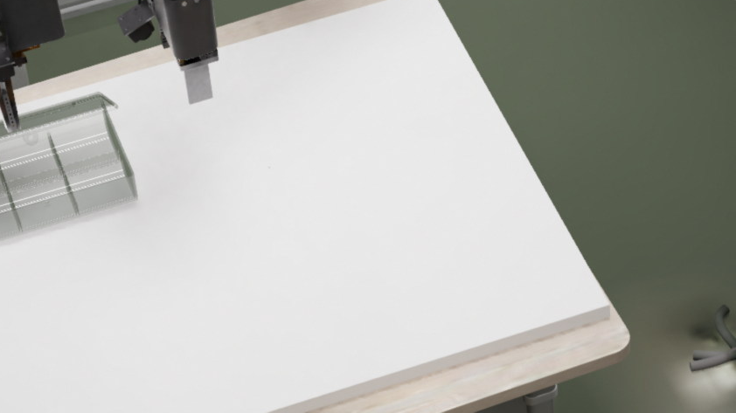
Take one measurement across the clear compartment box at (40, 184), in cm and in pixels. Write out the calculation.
Real size ≈ 12.1 cm
Endpoints: (20, 114), (52, 226)
Size in pixels = sqrt((52 - 20)^2 + (226 - 114)^2) = 116 px
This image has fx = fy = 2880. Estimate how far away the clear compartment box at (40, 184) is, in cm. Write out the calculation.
Depth = focal length * real size / size in pixels = 2880 * 12.1 / 116 = 300.4 cm
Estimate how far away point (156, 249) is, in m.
2.824
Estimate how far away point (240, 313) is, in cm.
274.9
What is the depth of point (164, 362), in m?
2.710
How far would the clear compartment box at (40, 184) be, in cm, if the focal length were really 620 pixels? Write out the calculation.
Depth = focal length * real size / size in pixels = 620 * 12.1 / 116 = 64.7 cm
